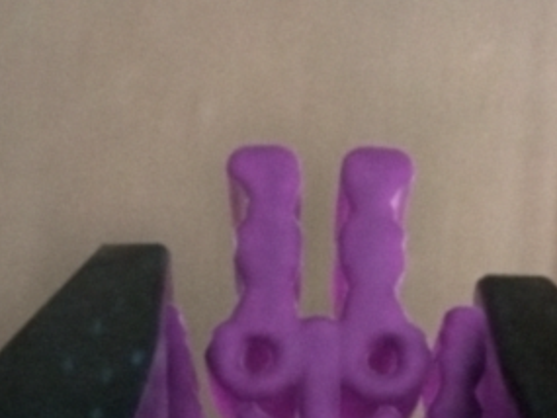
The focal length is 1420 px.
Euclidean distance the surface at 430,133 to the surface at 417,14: 1.1 cm.
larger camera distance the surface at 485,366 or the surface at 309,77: The surface at 309,77.
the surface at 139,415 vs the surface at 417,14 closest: The surface at 139,415.
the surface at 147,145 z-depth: 11.6 cm.
